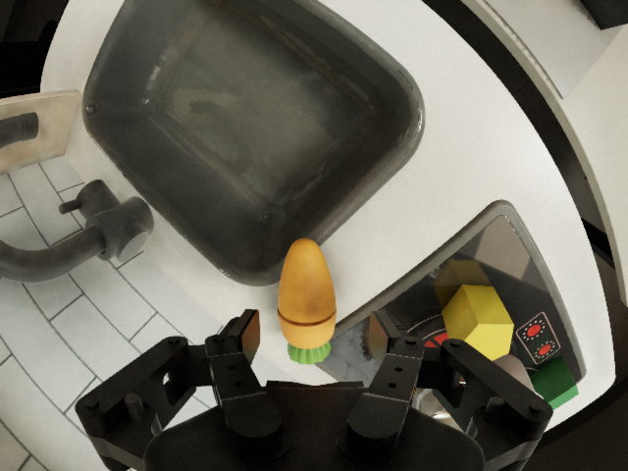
1. Which of the two, the tap spout at (33,272) or the green block at (556,388), is further from the camera?
green block
2. How far from the orange carrot at (302,292) is the tap spout at (33,272) in m? Number only.
0.163
3. How far back from the lens is the surface at (329,63) in m? Number only.
0.175
